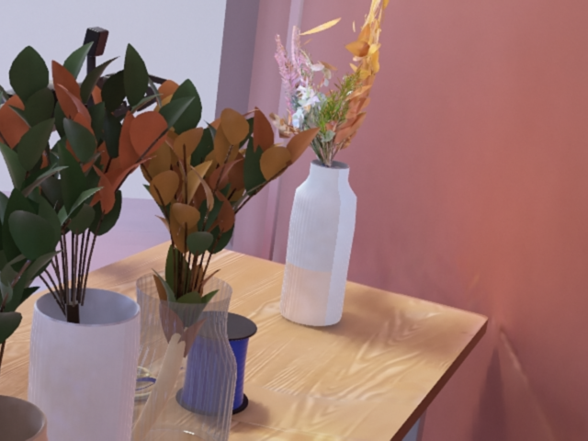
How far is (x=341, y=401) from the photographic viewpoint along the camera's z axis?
1.21 m

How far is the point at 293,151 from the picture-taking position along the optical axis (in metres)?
0.89

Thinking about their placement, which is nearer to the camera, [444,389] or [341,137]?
[341,137]

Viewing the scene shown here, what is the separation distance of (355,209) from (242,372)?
1.248 ft

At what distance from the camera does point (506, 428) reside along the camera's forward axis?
60.84 inches

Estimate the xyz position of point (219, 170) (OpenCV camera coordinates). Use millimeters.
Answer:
(-68, -45, 873)

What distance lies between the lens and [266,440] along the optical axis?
1.09m

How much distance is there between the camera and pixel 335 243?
4.640 feet

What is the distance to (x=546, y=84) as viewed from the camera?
1.48 meters

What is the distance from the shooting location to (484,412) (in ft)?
5.32

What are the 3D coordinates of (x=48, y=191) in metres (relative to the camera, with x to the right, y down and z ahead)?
(-0.212, -0.025, 0.829)

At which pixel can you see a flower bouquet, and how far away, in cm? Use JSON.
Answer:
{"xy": [369, 50], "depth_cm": 135.0}

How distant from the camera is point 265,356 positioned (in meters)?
1.32

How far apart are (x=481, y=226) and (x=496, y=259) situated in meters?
0.08

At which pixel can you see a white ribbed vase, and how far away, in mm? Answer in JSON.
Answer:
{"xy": [316, 234], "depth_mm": 1407}

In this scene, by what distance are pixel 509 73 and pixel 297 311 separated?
0.54m

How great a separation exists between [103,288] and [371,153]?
913mm

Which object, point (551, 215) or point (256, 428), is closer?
point (256, 428)

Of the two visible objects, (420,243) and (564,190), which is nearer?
(564,190)
